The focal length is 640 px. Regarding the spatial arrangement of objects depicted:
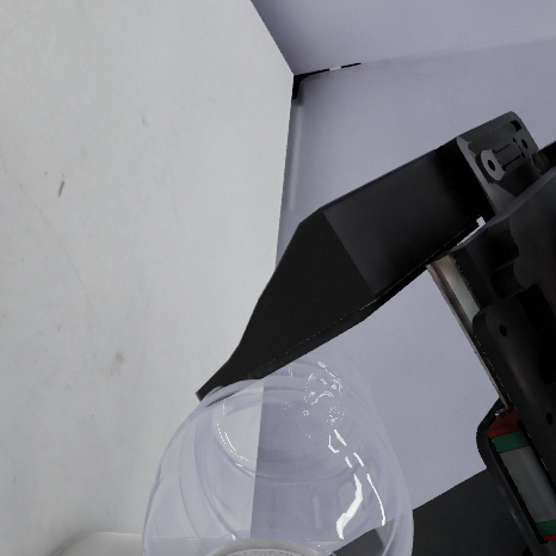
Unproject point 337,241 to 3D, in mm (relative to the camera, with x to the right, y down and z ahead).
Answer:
(12, -7, 125)

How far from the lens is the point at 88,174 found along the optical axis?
0.43 meters

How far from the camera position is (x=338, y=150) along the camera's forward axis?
81.9cm

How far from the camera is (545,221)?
0.13m

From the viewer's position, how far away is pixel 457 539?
0.502 ft

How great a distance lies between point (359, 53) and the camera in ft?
2.78

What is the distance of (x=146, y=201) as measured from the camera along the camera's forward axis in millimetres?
494

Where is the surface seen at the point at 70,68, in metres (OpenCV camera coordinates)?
(-0.144, -0.147, 0.412)

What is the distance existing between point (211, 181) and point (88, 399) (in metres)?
0.27

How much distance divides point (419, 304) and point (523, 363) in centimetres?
58.4

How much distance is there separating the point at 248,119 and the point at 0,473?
48.6 centimetres

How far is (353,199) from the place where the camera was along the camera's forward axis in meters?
0.13

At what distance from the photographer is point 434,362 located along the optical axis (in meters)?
0.65

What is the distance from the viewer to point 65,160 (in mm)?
403

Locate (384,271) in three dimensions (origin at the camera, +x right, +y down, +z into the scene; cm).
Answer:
(2.2, -0.1, 12.8)
